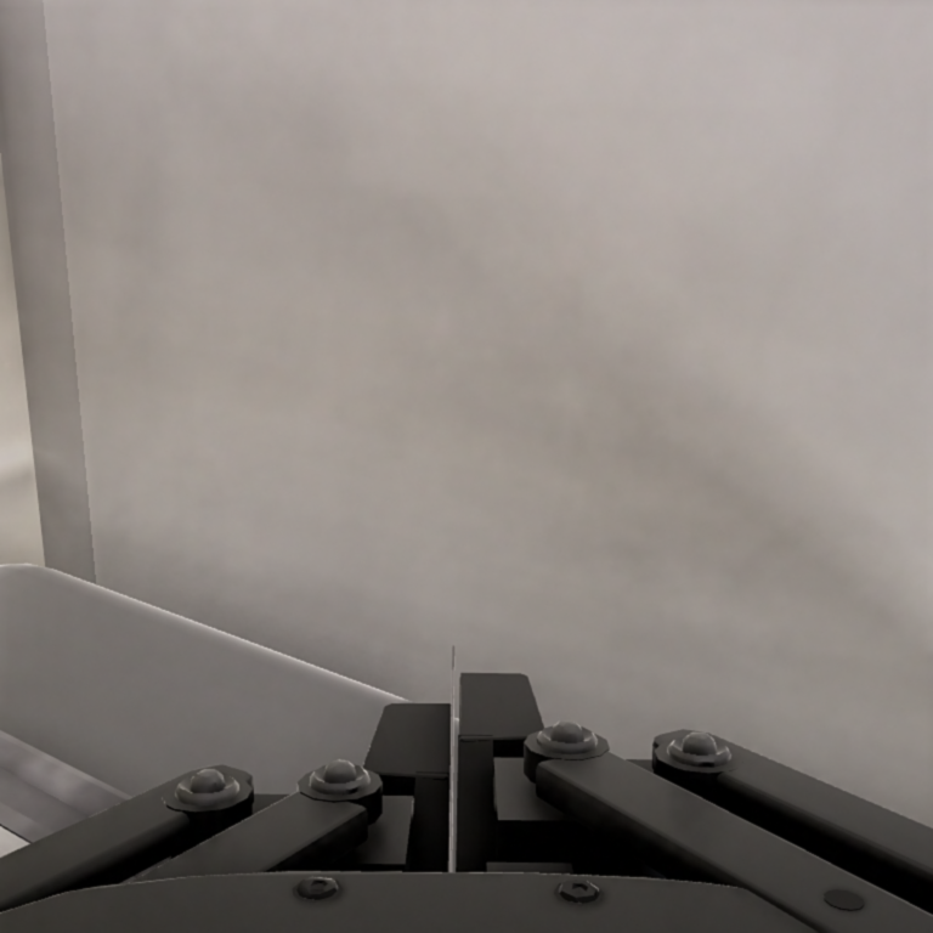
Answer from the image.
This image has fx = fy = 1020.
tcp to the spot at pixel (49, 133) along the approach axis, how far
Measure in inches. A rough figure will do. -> 5
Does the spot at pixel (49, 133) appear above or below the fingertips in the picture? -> above
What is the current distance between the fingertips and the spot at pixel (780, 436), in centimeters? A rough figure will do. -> 7
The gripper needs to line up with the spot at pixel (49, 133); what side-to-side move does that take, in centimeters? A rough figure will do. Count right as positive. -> -9
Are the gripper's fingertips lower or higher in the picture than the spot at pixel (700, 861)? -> higher
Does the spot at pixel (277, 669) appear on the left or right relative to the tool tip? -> left
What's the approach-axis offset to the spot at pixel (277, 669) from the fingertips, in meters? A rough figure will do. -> 0.07
